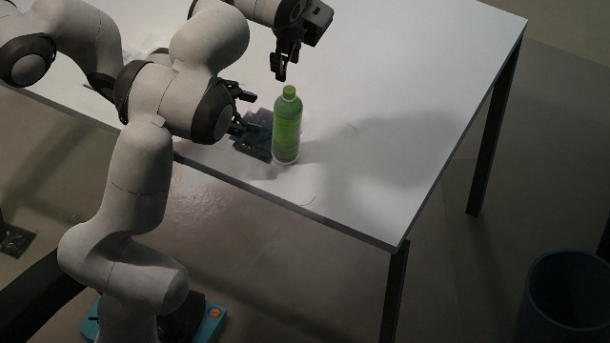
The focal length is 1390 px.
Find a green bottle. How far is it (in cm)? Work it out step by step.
Location: (291, 126)
Edge pixels: (273, 128), (301, 129)
Span in the image = √((301 − 273)² + (129 − 128)²) = 28 px
Physical span ≈ 6.1 cm
Depth = focal length × physical span / span in the image = 1390 × 6.1 / 28 = 302.8 cm
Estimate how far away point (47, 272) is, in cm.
320.1
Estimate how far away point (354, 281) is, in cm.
390.7
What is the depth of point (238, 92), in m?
3.07
